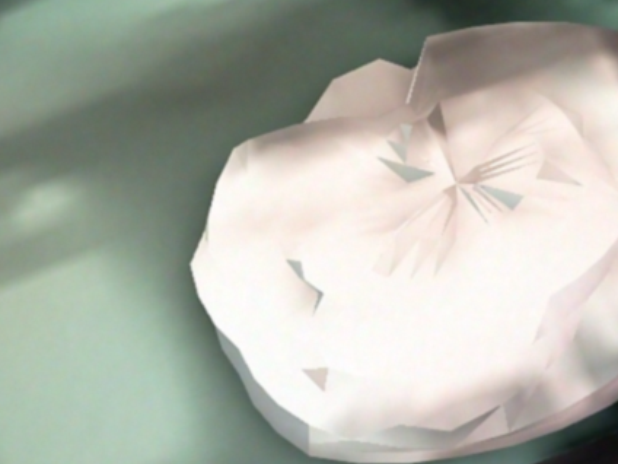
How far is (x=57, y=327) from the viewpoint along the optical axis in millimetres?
388

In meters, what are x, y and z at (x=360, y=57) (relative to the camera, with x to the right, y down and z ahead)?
(0.012, -0.042, 0.420)

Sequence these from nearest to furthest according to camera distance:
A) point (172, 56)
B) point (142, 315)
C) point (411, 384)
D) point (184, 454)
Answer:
point (411, 384) < point (184, 454) < point (142, 315) < point (172, 56)

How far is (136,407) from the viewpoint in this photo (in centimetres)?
36.9

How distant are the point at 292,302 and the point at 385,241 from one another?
26 mm

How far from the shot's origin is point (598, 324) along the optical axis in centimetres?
34.5

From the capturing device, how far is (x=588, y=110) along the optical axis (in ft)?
1.215

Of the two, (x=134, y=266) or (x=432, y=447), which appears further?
(x=134, y=266)

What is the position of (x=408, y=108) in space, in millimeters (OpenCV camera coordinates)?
(22, -27, 384)

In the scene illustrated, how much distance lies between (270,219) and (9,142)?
0.289ft

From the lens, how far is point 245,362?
36.1cm

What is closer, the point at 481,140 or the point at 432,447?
the point at 432,447

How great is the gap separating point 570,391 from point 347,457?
46 mm

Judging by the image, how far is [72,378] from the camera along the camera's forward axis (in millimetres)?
378

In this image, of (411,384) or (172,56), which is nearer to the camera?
(411,384)

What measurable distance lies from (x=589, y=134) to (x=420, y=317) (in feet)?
0.189

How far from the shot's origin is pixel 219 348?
1.228 feet

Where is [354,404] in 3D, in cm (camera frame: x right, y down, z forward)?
(0.9, 3.4, 34.2)

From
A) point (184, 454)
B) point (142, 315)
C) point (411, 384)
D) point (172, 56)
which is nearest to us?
point (411, 384)

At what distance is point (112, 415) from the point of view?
36.9cm

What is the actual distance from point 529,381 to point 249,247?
70 millimetres

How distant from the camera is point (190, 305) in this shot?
38.3 centimetres
